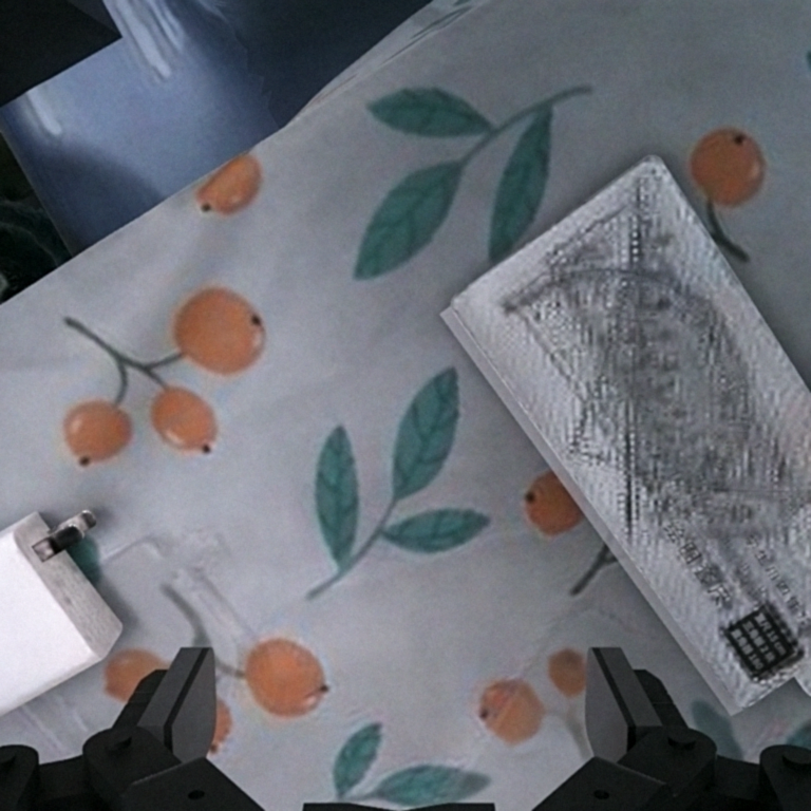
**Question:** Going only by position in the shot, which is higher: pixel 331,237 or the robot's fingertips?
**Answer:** Pixel 331,237 is higher in the shot.

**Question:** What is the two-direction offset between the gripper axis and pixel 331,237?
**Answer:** That's 22 mm left and 102 mm up.

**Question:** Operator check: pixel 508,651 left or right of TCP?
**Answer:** I'd say right.

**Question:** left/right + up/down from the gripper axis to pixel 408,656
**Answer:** You'd move 2 mm right and 39 mm down.

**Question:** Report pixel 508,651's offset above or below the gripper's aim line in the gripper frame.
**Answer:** Go 37 mm down.

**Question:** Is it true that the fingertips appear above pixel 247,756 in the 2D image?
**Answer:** Yes.

